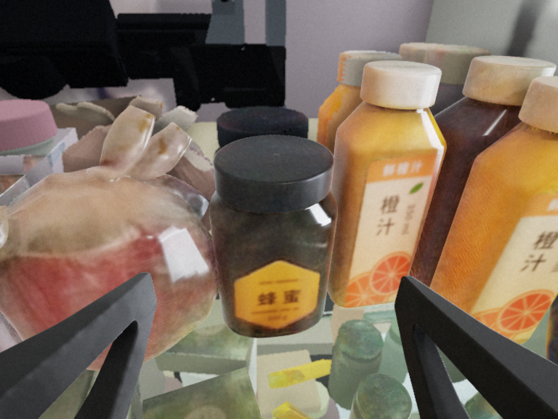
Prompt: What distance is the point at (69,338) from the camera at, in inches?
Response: Approximately 3 in.

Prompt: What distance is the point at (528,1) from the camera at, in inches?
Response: Approximately 8 in.

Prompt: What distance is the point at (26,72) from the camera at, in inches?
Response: Approximately 7 in.

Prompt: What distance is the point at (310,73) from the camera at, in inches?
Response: Approximately 8 in.

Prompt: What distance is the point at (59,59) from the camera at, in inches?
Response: Approximately 7 in.

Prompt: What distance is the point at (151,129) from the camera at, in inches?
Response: Approximately 7 in.

